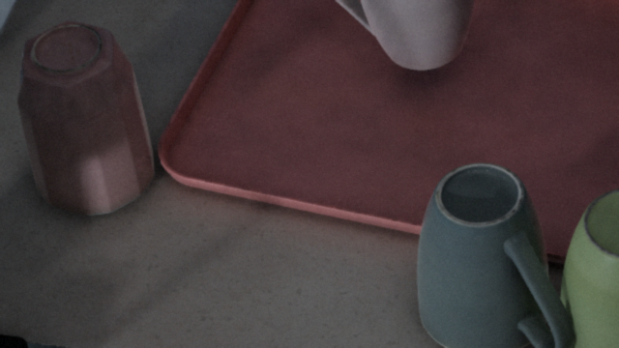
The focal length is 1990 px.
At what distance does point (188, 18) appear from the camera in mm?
1446

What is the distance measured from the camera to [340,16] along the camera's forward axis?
1.43m

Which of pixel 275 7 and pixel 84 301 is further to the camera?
pixel 275 7

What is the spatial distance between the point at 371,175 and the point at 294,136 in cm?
6.6

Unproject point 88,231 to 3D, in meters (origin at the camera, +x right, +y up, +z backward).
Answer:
(-0.145, -0.038, -1.306)

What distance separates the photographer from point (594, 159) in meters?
1.31

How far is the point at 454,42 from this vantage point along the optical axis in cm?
130.7

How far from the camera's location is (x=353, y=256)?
4.169 feet

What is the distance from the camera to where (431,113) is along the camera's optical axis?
1.35m

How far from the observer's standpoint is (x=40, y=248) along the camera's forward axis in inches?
51.16

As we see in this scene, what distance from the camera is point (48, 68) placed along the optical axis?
125.6 cm

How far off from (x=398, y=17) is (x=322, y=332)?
0.21 metres

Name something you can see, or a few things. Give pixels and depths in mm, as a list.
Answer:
- pink mug [94, 72]: 1251 mm

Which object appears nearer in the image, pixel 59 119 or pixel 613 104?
pixel 59 119

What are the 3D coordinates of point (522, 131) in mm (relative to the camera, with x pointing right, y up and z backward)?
(143, 28, -1331)

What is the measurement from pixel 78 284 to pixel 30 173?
0.365 ft

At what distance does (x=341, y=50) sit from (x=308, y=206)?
0.528 ft
